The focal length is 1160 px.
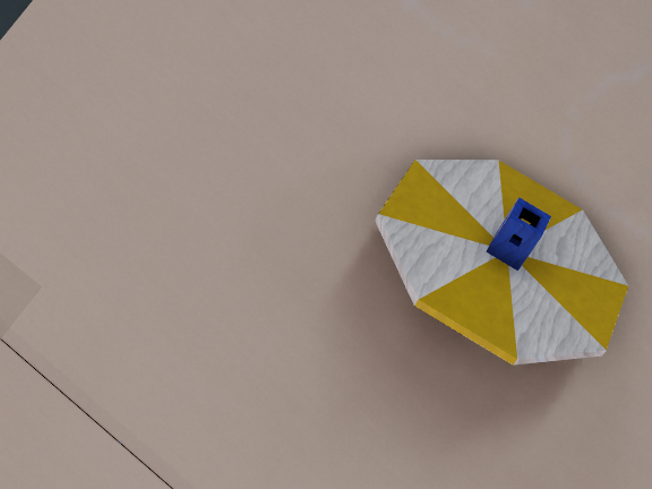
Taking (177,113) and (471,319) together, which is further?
(177,113)

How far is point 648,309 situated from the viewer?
1.653 ft

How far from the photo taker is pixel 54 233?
50.8cm

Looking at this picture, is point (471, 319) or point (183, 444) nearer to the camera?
point (471, 319)

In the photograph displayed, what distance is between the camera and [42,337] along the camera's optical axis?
50.2cm

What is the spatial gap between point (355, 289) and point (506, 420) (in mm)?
86

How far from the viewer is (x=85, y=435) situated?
0.496 m

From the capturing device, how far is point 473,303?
44.3cm

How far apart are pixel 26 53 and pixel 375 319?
19.4 centimetres

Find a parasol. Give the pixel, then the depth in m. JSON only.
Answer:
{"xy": [456, 249], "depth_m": 0.461}

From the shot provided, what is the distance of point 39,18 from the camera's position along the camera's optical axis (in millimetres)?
522

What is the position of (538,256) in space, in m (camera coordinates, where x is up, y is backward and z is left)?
(-0.005, -0.475, -0.087)

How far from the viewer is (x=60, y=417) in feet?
1.630

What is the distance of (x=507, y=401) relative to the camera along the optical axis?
0.498 m

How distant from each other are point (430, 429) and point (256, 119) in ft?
0.510

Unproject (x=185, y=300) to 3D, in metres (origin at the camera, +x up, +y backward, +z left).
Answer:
(-0.024, -0.504, 0.061)

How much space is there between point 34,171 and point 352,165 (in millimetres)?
139
